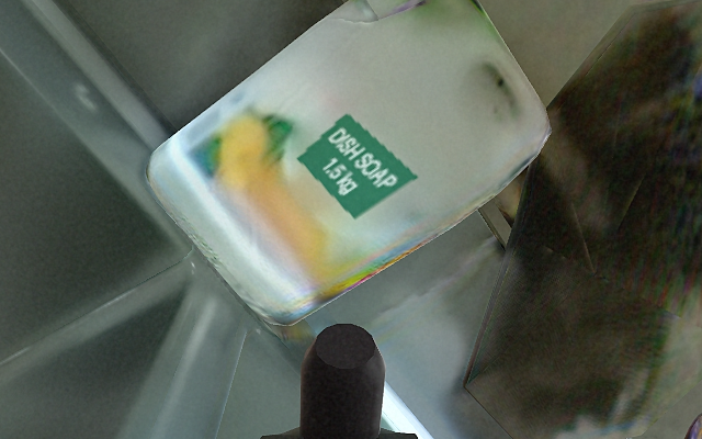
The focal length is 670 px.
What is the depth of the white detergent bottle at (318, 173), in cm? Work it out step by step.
True size ≈ 22.8 cm
Opposite edges: (206, 256), (502, 38)
Size in the image = √((502 − 206)² + (256 − 38)²) = 368 px
Depth = focal length × true size ÷ size in the image = 670 × 22.8 ÷ 368 = 41.5 cm
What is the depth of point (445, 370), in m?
0.57
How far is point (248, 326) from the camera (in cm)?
45.1
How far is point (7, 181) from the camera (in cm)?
40.4
